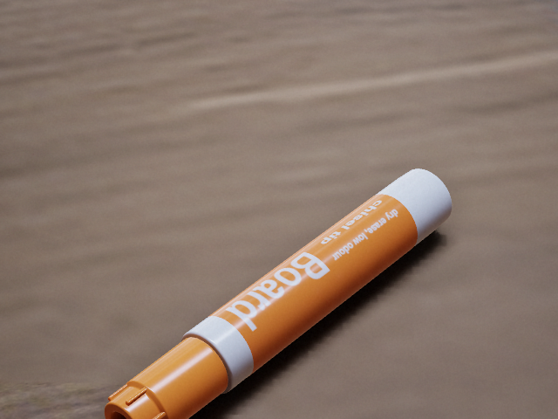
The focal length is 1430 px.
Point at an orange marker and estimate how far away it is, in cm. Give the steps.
Pixel: (282, 307)
Endpoints: (301, 248), (342, 302)
Size in the image = √((342 − 301)² + (302 − 248)²) = 68 px
Actual size ≈ 1.8 cm
Depth = focal length × actual size / size in the image = 1430 × 1.8 / 68 = 37.9 cm
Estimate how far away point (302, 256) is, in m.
0.380
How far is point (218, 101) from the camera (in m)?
0.469
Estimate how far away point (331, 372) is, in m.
0.373
